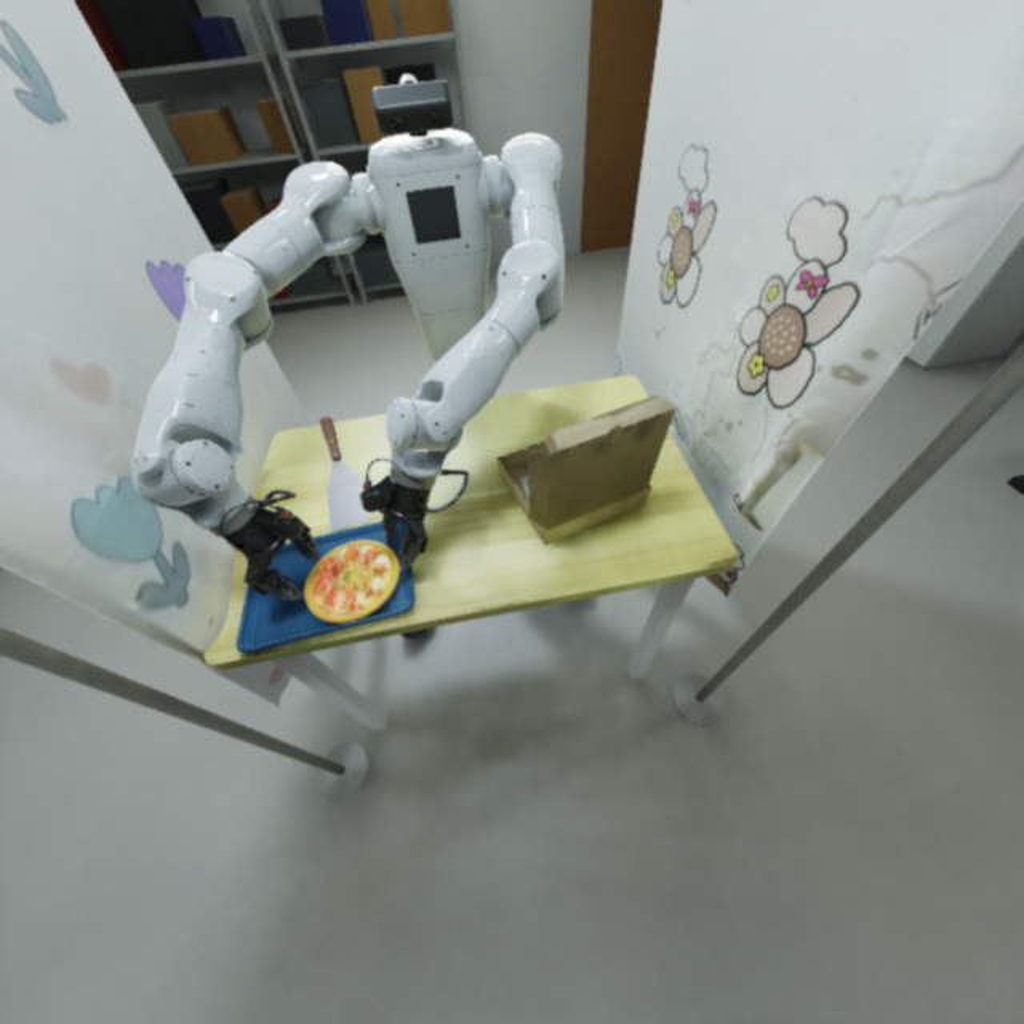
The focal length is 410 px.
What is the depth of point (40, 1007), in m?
0.948
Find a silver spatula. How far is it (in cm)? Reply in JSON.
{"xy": [344, 506], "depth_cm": 87.9}
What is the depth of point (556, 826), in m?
1.089
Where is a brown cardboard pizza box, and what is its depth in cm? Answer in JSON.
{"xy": [612, 471], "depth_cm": 68.3}
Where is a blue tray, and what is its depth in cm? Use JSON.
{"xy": [288, 620], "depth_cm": 71.2}
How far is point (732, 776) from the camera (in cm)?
112.9
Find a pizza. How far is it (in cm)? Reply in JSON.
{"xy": [357, 584], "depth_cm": 71.8}
